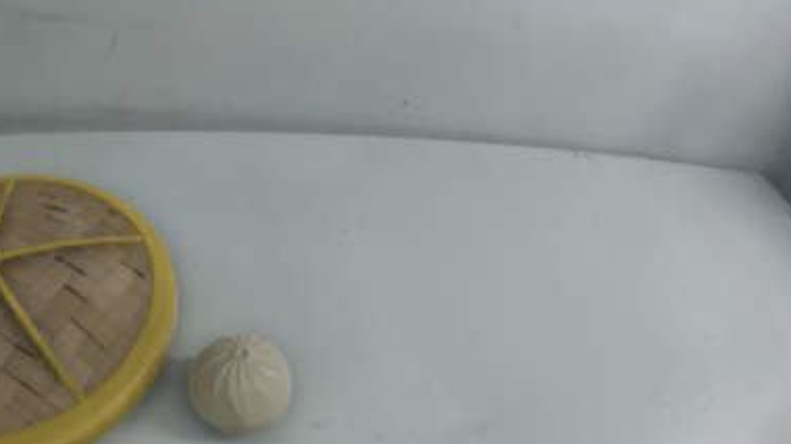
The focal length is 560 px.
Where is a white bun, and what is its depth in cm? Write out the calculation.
Location: (259, 388)
Opposite edges: (189, 383), (290, 383)
Size in pixels = 290 - 189 = 101 px
Actual size ~ 5.0 cm
Depth = focal length * actual size / size in pixels = 560 * 5.0 / 101 = 27.7 cm
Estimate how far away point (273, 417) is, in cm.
26.8
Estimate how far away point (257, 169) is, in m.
0.443
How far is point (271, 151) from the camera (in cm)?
46.6
